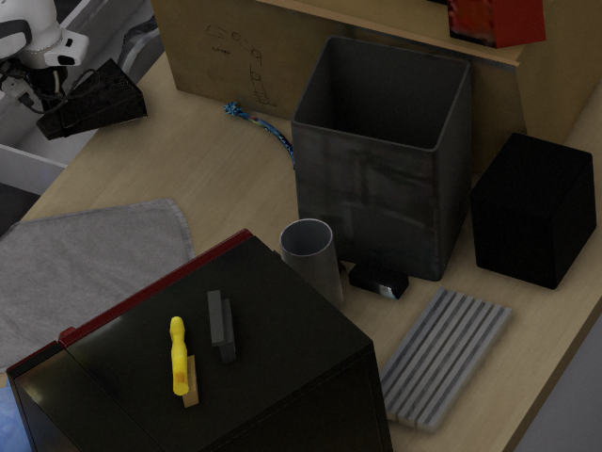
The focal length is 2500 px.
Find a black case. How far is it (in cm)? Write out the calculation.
Location: (556, 184)
Edge pixels: (512, 277), (553, 142)
Apparent size = sqrt((553 - 512)^2 + (277 - 142)^2) = 141 px
True size: about 24.5 cm
Distance = focal length * true size / apparent size = 2500 * 24.5 / 141 = 434.4 cm
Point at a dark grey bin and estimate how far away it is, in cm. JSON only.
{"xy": [396, 189], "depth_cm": 423.9}
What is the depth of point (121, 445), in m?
3.79
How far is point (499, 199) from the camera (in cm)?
422.3
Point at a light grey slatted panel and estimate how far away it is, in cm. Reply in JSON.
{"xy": [461, 374], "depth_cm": 416.5}
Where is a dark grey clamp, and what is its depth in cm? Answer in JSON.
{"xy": [225, 321], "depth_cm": 390.6}
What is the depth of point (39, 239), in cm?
457.6
